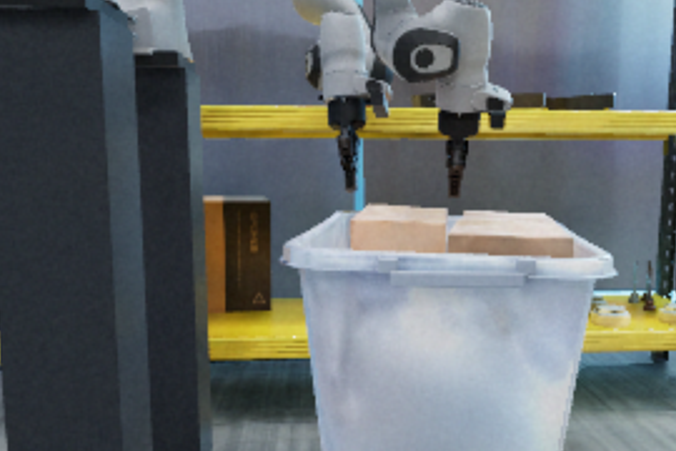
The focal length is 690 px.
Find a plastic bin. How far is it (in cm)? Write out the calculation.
Pixel: (414, 407)
Opposite edges: (308, 342), (580, 356)
Apparent span = √((580 − 308)² + (356 − 342)²) = 272 px
Actual span ≈ 37.2 cm
Depth = focal length × actual span / apparent span = 690 × 37.2 / 272 = 94.4 cm
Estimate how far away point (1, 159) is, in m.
0.812
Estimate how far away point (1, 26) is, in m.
0.792
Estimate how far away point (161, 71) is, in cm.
129.0
